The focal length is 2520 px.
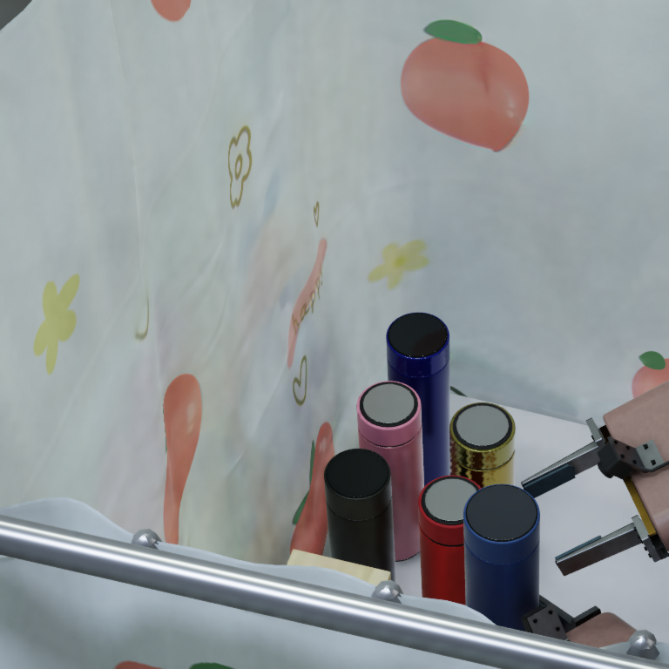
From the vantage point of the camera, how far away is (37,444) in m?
1.784

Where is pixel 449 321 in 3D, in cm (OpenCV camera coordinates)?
(12.6, -1.4, 274.0)

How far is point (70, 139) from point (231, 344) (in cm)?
55.4

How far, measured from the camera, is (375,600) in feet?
4.035

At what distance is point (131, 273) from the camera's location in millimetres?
1896

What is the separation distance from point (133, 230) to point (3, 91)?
27.9cm

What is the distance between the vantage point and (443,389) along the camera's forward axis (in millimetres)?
2564

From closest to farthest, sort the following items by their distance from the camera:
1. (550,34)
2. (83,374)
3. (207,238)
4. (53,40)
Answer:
(53,40) < (83,374) < (207,238) < (550,34)

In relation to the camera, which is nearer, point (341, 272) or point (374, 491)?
point (374, 491)

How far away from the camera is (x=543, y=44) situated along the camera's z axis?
7.839 feet

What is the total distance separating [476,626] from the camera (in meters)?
1.216

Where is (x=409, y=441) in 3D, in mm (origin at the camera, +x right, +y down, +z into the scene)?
(74, 105, 2478)

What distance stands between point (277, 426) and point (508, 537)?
1.323 feet

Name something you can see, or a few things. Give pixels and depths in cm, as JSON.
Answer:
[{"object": "pink cylinder", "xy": [381, 426], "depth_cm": 245.4}, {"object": "blue cylinder", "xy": [489, 525], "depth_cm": 210.4}, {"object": "gold-rimmed cylinder", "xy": [483, 435], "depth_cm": 243.9}, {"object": "black cylinder", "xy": [362, 471], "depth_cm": 240.6}]

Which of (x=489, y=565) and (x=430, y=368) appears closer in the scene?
(x=489, y=565)

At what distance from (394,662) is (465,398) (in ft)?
4.707

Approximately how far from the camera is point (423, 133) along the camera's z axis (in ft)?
8.249

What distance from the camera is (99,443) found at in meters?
1.923
